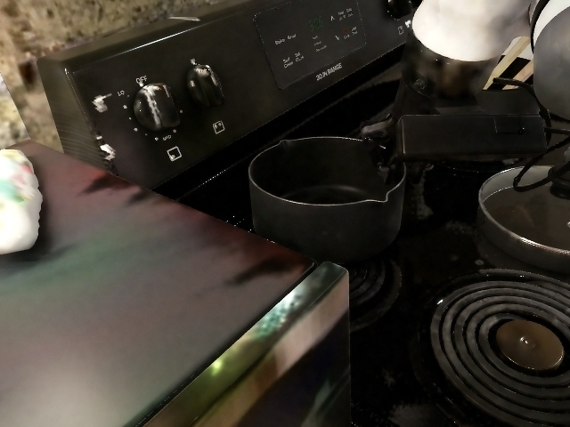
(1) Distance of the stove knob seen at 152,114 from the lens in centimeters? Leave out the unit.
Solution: 48.0
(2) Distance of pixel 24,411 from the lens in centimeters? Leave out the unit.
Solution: 19.2
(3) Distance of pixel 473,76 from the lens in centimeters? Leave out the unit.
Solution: 40.7
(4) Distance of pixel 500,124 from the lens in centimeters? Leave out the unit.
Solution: 40.9
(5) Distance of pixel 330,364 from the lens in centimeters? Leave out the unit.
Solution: 26.3
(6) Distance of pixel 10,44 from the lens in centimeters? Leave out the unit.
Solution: 45.5
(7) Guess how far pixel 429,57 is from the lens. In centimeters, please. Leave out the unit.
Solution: 40.2
